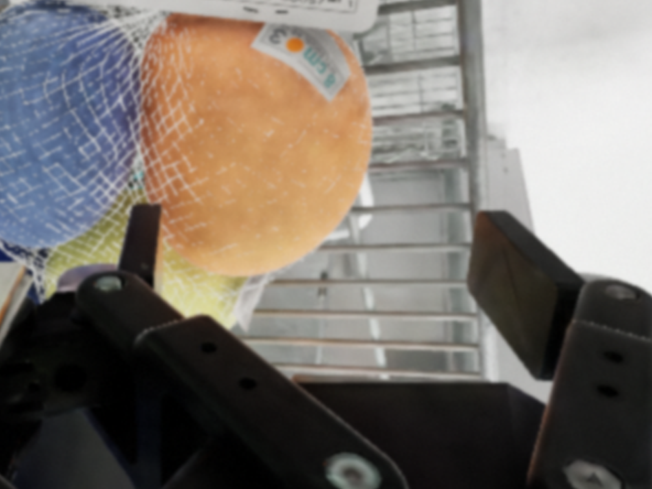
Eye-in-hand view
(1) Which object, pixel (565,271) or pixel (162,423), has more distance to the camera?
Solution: pixel (565,271)
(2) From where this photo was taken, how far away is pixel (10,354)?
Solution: 10.2 cm
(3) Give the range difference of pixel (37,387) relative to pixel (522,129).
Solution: -99.2 cm
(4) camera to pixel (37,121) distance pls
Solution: 15.5 cm
